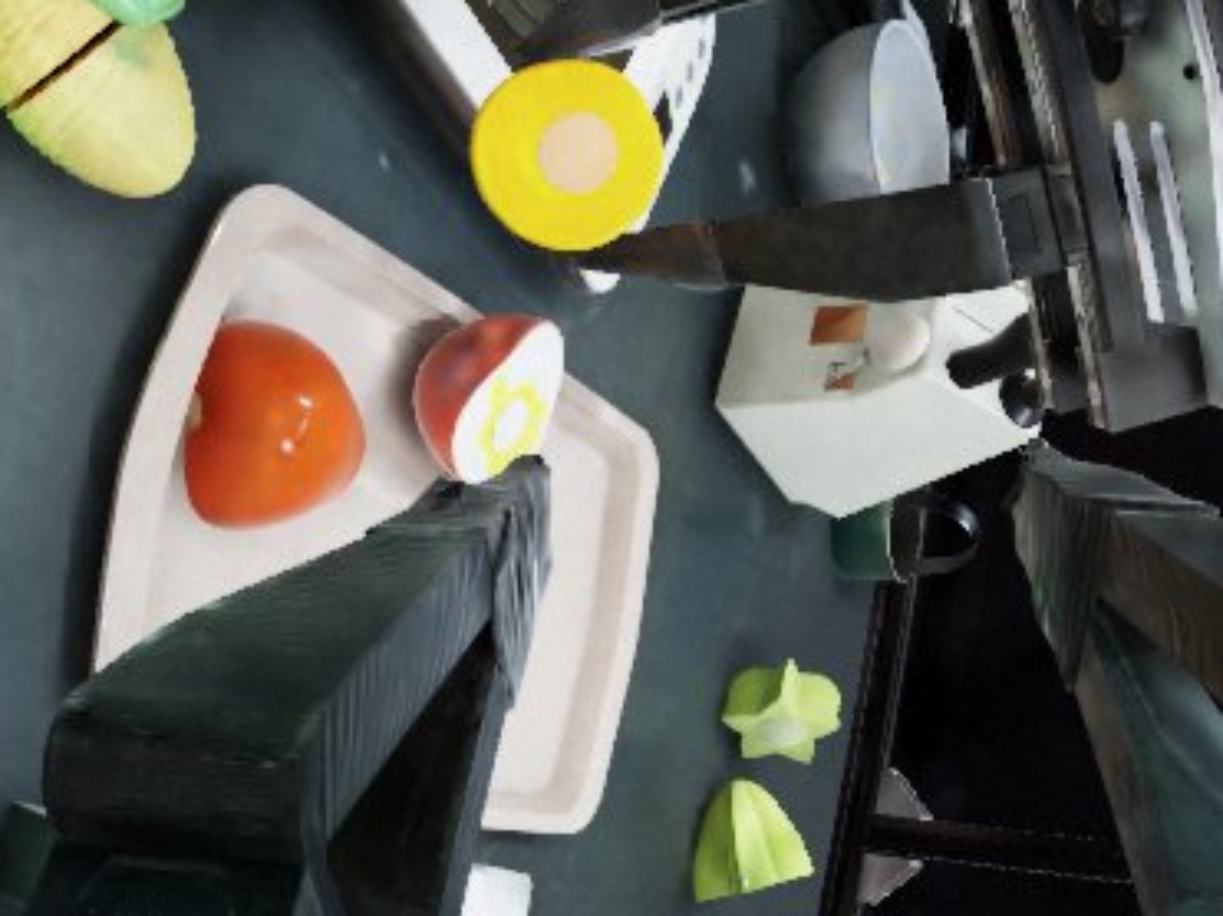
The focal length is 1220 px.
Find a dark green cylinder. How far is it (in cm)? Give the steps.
Pixel: (878, 551)
Opposite edges: (831, 553), (975, 519)
Size in pixels = sqrt((975 - 831)^2 + (553 - 519)^2) = 148 px
True size: about 7.7 cm
Depth = focal length * true size / size in pixels = 1220 * 7.7 / 148 = 63.5 cm
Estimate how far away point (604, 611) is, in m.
0.434
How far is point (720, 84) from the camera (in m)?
0.518
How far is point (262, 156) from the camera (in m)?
0.298
